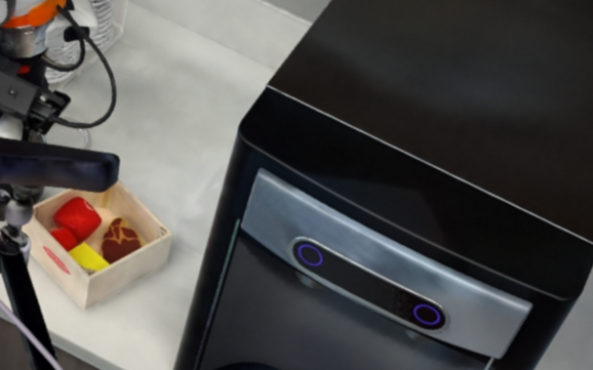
Prompt: Looking at this photo, is the spot at (134, 230) or the spot at (323, 212) farther from where the picture was taken?
1. the spot at (134, 230)
2. the spot at (323, 212)
Response: 1

Prompt: Find out if the spot at (586, 321) is farther than 0.95 metres from the camera
1. No
2. Yes
Response: 2

Prompt: Kindly provide the distance between the spot at (134, 230) and the spot at (6, 116).
1. 0.11 metres
2. 0.46 metres
3. 0.23 metres
Response: 3

Prompt: So how far away from us is the spot at (95, 269) in this picture?
1. 0.97 metres
2. 4.72 metres
3. 1.64 metres
4. 2.78 metres
Response: 3

Prompt: The spot at (95, 269) is how far from the spot at (145, 337)?
1. 0.05 metres
2. 0.11 metres
3. 0.02 metres
Response: 2

Prompt: distance from camera to the spot at (6, 116)?
1. 1.61 metres
2. 3.02 metres
3. 5.65 metres
Response: 1

Prompt: For this image, determine the depth of the spot at (518, 60).
1. 1.43 metres
2. 0.68 metres
3. 0.32 metres
4. 3.03 metres
Response: 1

Prompt: In this picture, how far from the camera is the spot at (145, 337)?
1. 2.44 metres
2. 1.09 metres
3. 1.63 metres
4. 3.65 metres
Response: 3

